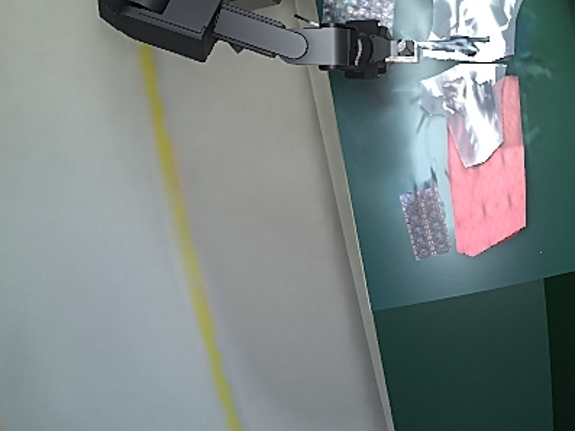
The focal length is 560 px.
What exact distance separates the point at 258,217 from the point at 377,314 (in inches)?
34.83

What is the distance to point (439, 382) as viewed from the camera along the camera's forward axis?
43.69 inches

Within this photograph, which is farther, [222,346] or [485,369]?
[222,346]

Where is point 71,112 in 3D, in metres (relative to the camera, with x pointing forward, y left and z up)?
(1.999, 0.832, 0.372)

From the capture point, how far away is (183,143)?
1.923m

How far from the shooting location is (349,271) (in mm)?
1893

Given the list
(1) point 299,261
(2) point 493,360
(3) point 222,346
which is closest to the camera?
(2) point 493,360

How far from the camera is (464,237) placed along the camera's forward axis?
3.357ft

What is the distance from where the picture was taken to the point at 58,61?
1.968m

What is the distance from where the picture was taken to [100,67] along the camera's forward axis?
193.3 centimetres

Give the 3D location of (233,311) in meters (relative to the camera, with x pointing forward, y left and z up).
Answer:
(2.024, 0.199, -0.354)

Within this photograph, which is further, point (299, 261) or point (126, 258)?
point (126, 258)

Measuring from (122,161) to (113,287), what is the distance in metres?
0.501

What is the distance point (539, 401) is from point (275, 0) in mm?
1354

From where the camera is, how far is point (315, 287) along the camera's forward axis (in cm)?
193.3

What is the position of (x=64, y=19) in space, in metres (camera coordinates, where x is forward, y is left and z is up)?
(1.927, 0.873, 0.718)

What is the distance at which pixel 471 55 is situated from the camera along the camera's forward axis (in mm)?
928

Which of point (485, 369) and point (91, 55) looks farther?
point (91, 55)

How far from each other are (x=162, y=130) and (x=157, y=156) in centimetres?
9.7

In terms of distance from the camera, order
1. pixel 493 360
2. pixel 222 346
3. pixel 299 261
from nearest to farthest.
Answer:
pixel 493 360 < pixel 299 261 < pixel 222 346

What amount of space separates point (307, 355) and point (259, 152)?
0.753 m

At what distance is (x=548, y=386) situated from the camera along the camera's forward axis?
1.063 metres

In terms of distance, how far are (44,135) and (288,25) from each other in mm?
1064
